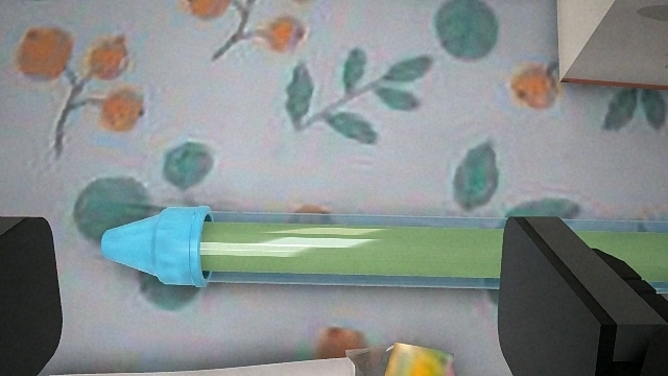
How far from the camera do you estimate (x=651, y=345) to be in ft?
0.20

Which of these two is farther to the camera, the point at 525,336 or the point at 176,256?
the point at 176,256

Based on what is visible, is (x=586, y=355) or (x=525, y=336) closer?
(x=586, y=355)

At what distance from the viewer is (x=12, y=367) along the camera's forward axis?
91 mm

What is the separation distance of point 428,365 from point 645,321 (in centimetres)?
21.7

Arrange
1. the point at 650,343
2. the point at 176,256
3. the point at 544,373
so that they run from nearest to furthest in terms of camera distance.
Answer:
the point at 650,343
the point at 544,373
the point at 176,256

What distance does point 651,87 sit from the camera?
1.044ft

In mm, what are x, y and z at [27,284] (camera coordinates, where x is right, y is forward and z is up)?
(-43, 95, -13)

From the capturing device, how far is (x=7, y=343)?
0.293 feet

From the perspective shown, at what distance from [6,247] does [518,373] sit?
0.07 meters

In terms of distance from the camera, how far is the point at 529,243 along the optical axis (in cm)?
9.0

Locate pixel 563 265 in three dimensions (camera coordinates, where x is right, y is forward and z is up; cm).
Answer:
(2.7, 8.0, -0.9)

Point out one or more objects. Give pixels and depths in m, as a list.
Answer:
- toy tube [359, 254]: 0.265 m

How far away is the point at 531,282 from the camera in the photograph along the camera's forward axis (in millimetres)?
89

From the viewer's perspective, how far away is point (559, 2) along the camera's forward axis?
33.0 cm

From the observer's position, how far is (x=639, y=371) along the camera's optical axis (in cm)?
6.6
